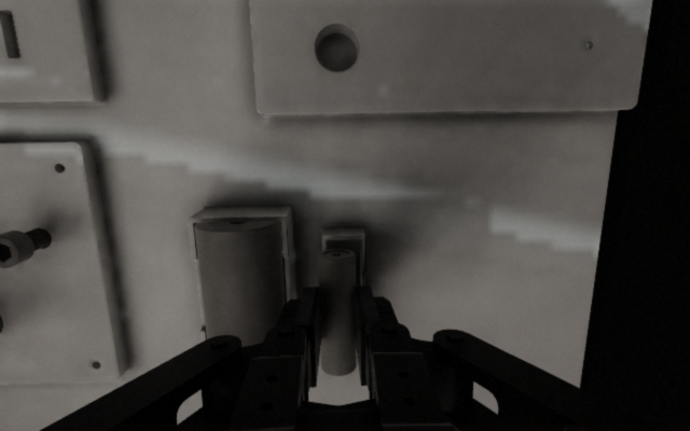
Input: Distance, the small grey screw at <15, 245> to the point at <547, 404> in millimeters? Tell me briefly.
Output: Looks like 178 millimetres.
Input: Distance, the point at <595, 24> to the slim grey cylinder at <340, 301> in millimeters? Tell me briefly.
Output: Looks like 143 millimetres.
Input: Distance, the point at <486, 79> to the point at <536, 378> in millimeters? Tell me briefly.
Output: Looks like 107 millimetres.
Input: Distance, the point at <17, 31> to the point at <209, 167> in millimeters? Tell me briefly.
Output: Looks like 83 millimetres.
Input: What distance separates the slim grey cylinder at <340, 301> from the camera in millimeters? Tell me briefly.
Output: I'd estimate 148 millimetres.
